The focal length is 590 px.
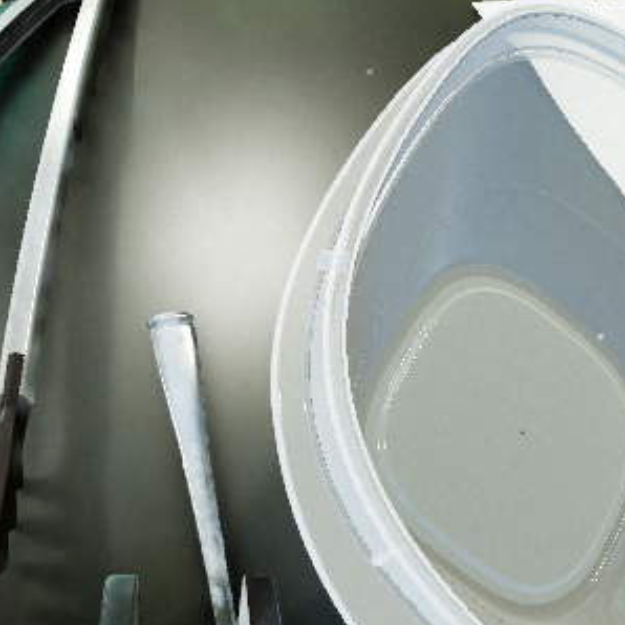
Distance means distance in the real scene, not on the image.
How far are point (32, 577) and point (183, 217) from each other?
0.392ft

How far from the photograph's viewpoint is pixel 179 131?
0.20 m

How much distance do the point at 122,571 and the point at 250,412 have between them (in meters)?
0.06

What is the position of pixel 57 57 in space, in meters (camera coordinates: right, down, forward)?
(-0.094, -0.107, 0.207)

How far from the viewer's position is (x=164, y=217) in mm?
185

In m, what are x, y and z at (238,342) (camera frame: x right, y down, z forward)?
(-0.022, 0.009, 0.172)

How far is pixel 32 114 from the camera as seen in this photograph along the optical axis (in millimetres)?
194

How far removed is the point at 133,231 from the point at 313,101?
8.7 centimetres

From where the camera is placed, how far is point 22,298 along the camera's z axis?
0.453 feet

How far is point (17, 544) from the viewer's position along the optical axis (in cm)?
13.7

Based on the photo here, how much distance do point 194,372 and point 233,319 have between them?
0.071 feet

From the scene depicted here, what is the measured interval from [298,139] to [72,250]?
88 mm

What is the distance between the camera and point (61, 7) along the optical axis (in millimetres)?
220

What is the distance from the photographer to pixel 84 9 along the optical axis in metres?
0.20

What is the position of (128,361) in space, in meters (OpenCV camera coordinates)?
(-0.053, 0.014, 0.164)

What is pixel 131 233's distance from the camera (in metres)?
0.18

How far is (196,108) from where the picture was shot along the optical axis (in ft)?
0.68
